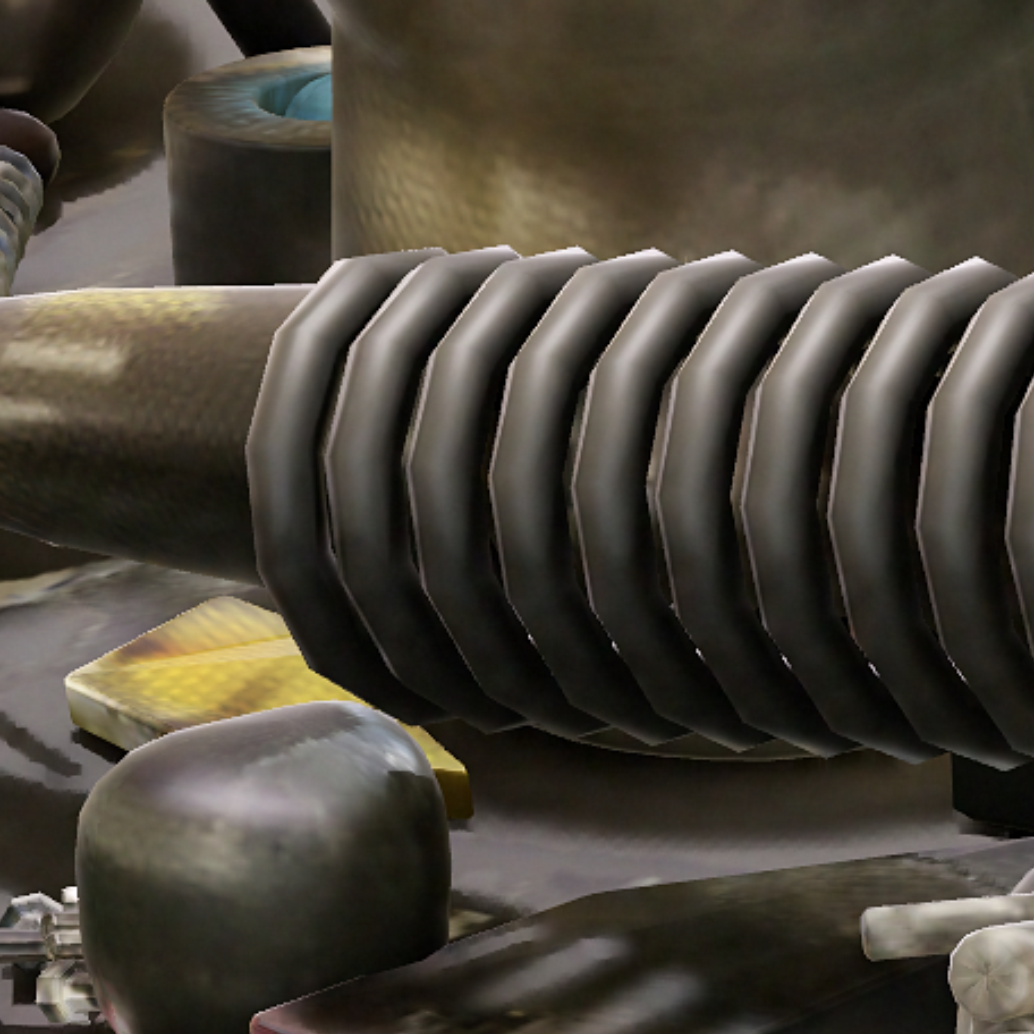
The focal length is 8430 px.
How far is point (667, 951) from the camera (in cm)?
54.7
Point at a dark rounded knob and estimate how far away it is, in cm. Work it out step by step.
Pixel: (171, 883)
Edges: (99, 1008), (415, 741)
Span in pixels = √((415 - 99)² + (1008 - 741)²) = 414 px
True span ≈ 2.7 cm
Distance from the camera = focal length × true span / span in pixels = 8430 × 2.7 / 414 = 55.0 cm
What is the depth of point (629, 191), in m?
0.589
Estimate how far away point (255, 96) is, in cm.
68.2
